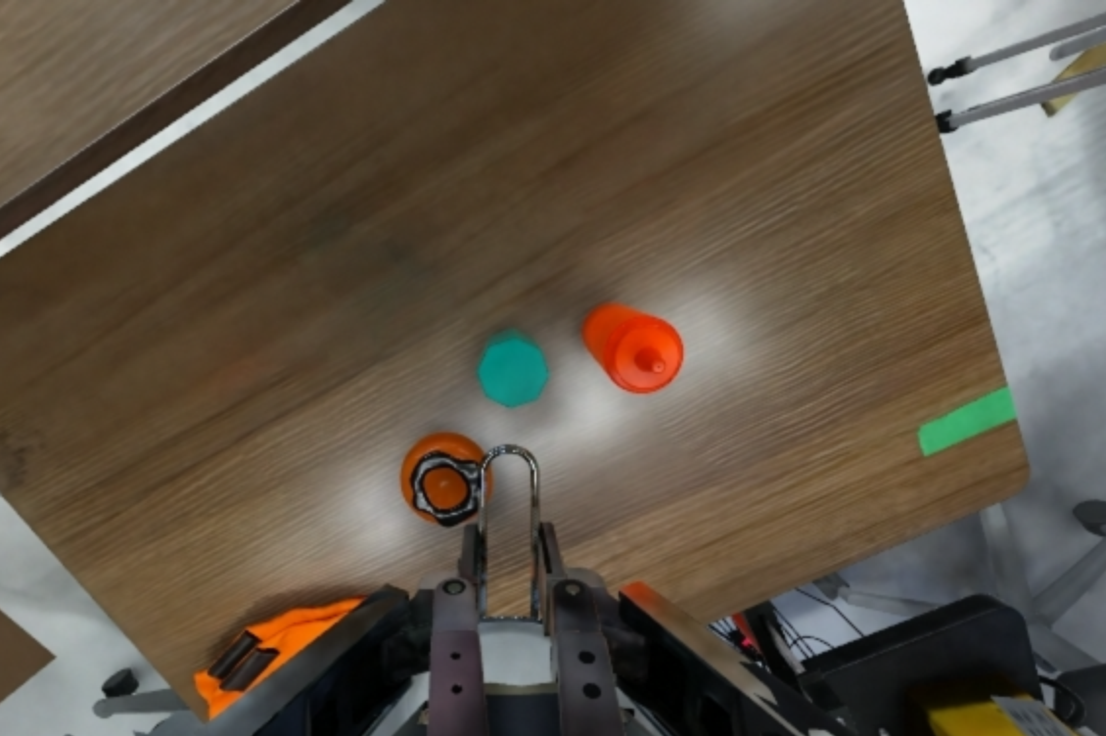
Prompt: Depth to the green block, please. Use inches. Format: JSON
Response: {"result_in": 10.2}

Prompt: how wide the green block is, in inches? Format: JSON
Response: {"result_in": 1.5}

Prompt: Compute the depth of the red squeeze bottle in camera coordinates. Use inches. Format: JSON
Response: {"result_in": 7.2}

